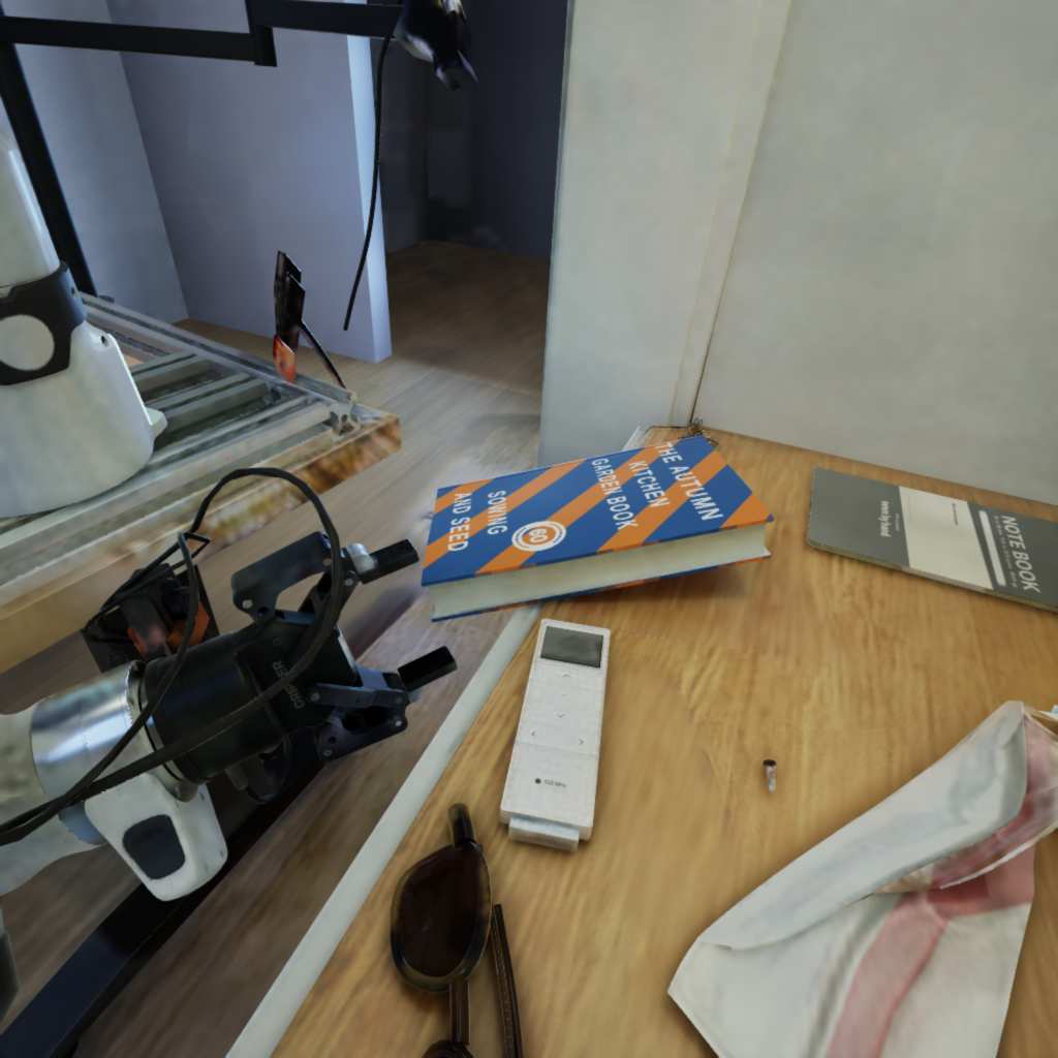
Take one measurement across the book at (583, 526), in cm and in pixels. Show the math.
Physical size ≈ 23.1 cm
Edges: (424, 557), (754, 493)
Apparent size = √((754 - 424)² + (557 - 493)²) = 336 px
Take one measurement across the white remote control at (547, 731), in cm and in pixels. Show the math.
Physical size ≈ 4.2 cm
Edges: (518, 725), (600, 742)
Apparent size = √((600 - 518)² + (742 - 725)²) = 84 px
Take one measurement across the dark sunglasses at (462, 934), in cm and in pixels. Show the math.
Physical size ≈ 4.6 cm
Edges: (390, 948), (505, 927)
Apparent size = √((505 - 390)² + (948 - 927)²) = 117 px
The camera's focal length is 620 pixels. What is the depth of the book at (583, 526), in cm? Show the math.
Depth = focal length · physical size / apparent size = 620 · 23.1 / 336 = 42.6 cm
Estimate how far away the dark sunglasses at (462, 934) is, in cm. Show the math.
Depth = focal length · physical size / apparent size = 620 · 4.6 / 117 = 24.4 cm
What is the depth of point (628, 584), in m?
0.42
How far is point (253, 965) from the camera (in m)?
0.86
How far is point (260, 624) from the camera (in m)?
0.36
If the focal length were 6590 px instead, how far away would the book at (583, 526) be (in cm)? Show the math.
Depth = focal length · physical size / apparent size = 6590 · 23.1 / 336 = 453.1 cm
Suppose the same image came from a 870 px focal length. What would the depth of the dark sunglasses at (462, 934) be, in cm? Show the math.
Depth = focal length · physical size / apparent size = 870 · 4.6 / 117 = 34.2 cm
